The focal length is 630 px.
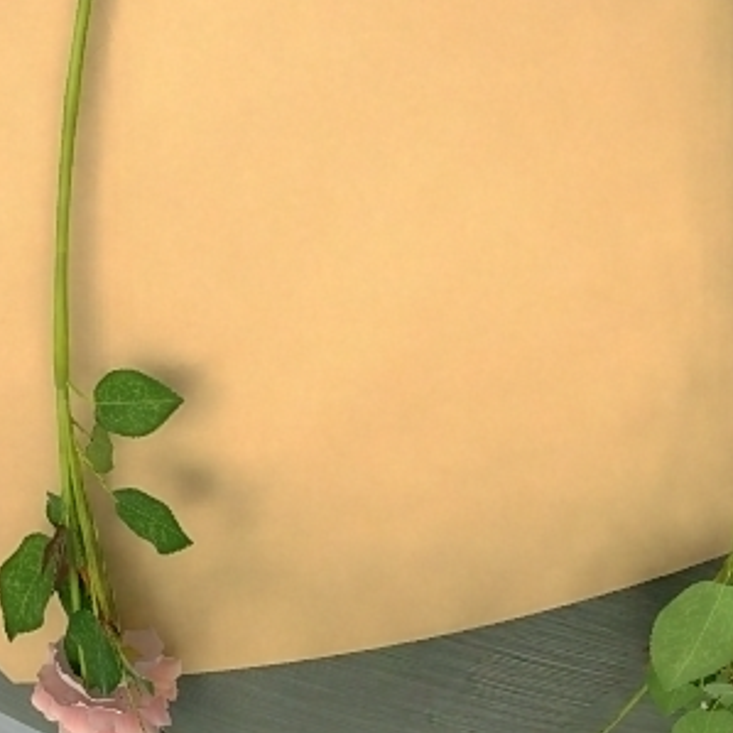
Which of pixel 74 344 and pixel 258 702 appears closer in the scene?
pixel 74 344

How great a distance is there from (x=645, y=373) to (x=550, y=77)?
10.3cm

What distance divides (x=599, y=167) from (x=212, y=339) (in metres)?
0.136

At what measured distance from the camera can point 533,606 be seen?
0.255 metres

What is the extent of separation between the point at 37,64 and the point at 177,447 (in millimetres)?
146

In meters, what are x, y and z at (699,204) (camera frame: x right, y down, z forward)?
(0.104, -0.050, 0.173)

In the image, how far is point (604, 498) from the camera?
226 millimetres

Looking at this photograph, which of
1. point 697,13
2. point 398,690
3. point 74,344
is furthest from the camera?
point 398,690

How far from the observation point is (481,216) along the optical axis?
18.2cm

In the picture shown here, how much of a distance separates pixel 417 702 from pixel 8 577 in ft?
0.694

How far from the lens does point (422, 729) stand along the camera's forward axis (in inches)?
12.32

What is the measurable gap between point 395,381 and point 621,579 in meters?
0.137

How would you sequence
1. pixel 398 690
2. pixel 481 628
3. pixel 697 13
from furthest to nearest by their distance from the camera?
pixel 398 690 → pixel 481 628 → pixel 697 13

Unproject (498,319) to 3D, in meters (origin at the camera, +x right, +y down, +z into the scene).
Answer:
(0.042, -0.015, 0.197)

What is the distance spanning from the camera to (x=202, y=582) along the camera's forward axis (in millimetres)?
264

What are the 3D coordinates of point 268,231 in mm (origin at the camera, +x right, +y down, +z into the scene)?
(-30, -41, 189)

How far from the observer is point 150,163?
0.596 ft

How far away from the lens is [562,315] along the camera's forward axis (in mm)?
194

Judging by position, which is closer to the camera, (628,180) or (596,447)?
(628,180)

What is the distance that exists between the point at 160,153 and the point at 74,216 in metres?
0.039

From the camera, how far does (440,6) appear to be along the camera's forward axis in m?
0.155

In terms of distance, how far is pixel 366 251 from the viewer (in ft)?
0.623
